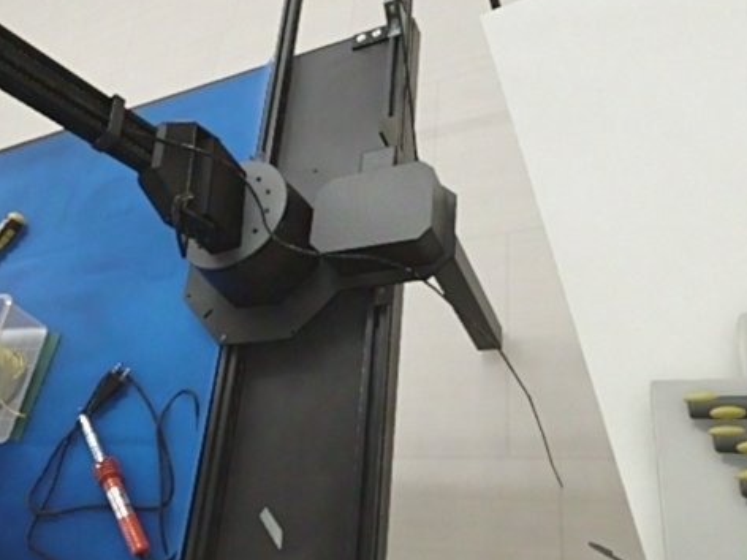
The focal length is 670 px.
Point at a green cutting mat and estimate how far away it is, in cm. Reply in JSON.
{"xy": [49, 339], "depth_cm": 86.1}
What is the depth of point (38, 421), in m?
0.809
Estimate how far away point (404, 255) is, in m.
0.592
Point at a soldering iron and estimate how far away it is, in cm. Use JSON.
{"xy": [103, 469], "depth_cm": 69.2}
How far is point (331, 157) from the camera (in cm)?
76.3
